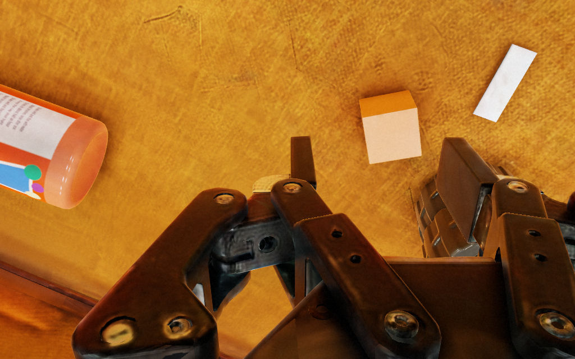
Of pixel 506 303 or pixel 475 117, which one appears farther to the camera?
pixel 475 117

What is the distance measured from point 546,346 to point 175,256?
0.229ft

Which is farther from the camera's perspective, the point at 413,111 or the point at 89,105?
the point at 89,105

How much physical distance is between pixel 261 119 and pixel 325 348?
0.18 meters

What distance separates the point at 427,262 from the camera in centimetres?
9.9

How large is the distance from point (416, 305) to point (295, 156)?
79 mm

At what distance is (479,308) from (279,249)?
0.06 meters

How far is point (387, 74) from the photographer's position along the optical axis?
227 millimetres

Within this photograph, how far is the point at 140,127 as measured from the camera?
0.25m

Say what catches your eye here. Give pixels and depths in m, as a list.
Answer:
- small orange cube (395, 109): 0.210 m

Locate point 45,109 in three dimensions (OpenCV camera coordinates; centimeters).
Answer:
(-11.8, -3.4, 22.1)

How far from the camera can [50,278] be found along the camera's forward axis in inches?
13.08

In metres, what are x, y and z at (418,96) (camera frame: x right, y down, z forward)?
(0.067, -0.042, 0.231)

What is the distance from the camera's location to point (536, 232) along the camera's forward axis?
3.84 inches

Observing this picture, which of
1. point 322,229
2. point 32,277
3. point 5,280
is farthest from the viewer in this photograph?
point 32,277

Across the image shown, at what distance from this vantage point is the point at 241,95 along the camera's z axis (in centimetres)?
23.7

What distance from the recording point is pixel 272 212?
0.402ft

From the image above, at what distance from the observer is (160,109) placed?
245 mm
